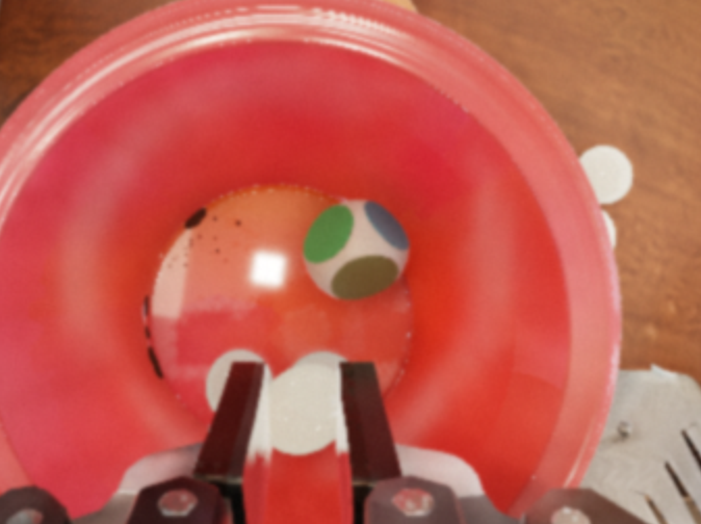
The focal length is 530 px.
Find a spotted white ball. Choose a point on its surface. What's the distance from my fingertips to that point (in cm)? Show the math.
Where the fingertips would meet: at (304, 404), depth ≈ 10.5 cm
Spotted white ball: at (365, 260), depth ≈ 11.8 cm
Ahead = object depth - fingertip depth = 11.8 - 10.5 = 1.3 cm
Right of the fingertips ≈ 1.3 cm
Down from the fingertips ≈ -3.0 cm
Total distance = √(ahead² + right² + down²) = √(1.3² + 1.3² + (-3.0)²) = 3.5 cm
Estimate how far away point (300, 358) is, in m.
0.146
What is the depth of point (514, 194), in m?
0.101
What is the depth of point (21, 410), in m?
0.106
